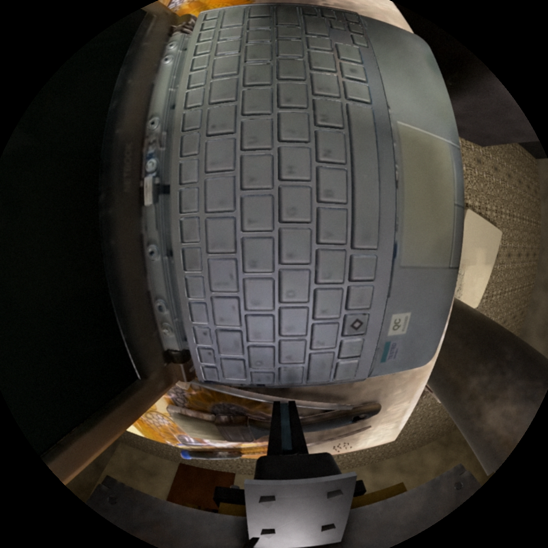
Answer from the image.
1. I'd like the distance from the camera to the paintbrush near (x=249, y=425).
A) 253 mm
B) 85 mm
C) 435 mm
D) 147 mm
D) 147 mm
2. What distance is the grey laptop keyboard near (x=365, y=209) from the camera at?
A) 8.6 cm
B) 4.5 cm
A) 8.6 cm
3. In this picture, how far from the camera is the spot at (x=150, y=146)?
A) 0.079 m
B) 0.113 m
A) 0.079 m
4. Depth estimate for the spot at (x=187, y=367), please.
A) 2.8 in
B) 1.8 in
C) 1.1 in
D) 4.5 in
D) 4.5 in
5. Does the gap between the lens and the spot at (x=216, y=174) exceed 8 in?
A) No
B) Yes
A) No
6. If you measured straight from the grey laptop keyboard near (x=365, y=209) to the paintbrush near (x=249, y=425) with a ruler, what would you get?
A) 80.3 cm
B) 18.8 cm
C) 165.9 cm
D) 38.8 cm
B) 18.8 cm
